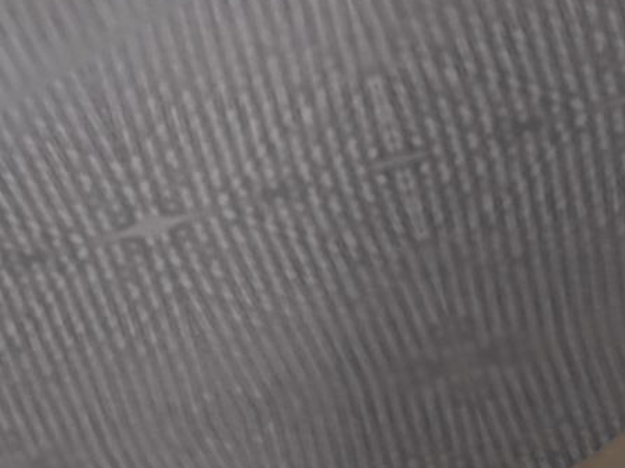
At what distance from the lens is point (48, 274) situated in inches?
3.12

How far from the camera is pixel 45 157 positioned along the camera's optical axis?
0.247 ft

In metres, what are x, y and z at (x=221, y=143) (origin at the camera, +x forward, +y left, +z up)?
(0.075, 0.005, 0.005)

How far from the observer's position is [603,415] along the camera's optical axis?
85 mm

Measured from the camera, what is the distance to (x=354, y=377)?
0.083 m

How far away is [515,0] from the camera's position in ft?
0.233

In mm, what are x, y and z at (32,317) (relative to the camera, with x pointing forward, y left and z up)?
(81, 15, -5)

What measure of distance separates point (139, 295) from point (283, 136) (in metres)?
0.013

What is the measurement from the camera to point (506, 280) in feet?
0.262

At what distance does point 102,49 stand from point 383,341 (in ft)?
0.075

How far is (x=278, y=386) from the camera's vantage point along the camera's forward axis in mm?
83

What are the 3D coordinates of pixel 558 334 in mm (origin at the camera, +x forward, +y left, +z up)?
(82, -14, -6)

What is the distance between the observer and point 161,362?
3.25 inches

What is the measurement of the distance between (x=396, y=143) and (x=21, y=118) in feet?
0.062

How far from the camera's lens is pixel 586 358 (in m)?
0.083
